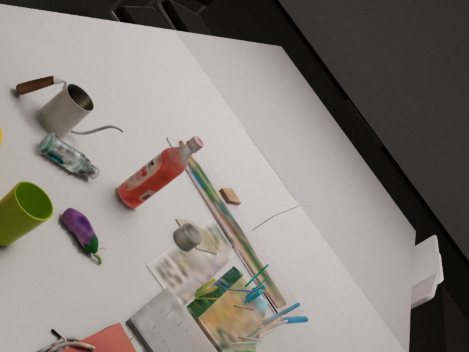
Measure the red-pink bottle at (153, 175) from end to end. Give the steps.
Physical size ~ 19.0 cm
Edges: (122, 200), (189, 148)
Apparent size = sqrt((189 - 122)**2 + (200 - 148)**2) = 85 px
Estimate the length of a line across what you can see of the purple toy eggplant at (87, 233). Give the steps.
Physical size ~ 3.4 cm
Edges: (78, 240), (93, 229)
Apparent size = sqrt((93 - 78)**2 + (240 - 229)**2) = 19 px
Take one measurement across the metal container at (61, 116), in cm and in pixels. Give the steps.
Physical size ~ 11.6 cm
Edges: (48, 130), (86, 92)
Apparent size = sqrt((86 - 48)**2 + (130 - 92)**2) = 54 px
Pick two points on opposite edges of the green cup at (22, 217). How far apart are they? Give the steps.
Physical size ~ 6.9 cm
Edges: (6, 194), (31, 230)
Apparent size = sqrt((31 - 6)**2 + (230 - 194)**2) = 44 px
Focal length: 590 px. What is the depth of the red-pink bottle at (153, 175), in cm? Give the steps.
Depth = focal length * physical size / apparent size = 590 * 19.0 / 85 = 131.9 cm
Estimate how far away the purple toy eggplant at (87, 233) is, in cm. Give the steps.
Depth = focal length * physical size / apparent size = 590 * 3.4 / 19 = 105.6 cm
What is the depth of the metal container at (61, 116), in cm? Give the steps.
Depth = focal length * physical size / apparent size = 590 * 11.6 / 54 = 126.7 cm
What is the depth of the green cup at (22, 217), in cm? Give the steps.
Depth = focal length * physical size / apparent size = 590 * 6.9 / 44 = 92.5 cm
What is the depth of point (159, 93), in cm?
184.4
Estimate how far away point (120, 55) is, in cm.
178.2
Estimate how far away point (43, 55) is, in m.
1.413
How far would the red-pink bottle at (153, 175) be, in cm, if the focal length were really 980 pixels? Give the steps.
Depth = focal length * physical size / apparent size = 980 * 19.0 / 85 = 219.1 cm
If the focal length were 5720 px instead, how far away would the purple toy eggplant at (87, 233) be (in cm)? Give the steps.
Depth = focal length * physical size / apparent size = 5720 * 3.4 / 19 = 1023.6 cm
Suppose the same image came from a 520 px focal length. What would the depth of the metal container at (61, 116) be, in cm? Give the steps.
Depth = focal length * physical size / apparent size = 520 * 11.6 / 54 = 111.7 cm
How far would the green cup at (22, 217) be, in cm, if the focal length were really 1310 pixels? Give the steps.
Depth = focal length * physical size / apparent size = 1310 * 6.9 / 44 = 205.4 cm
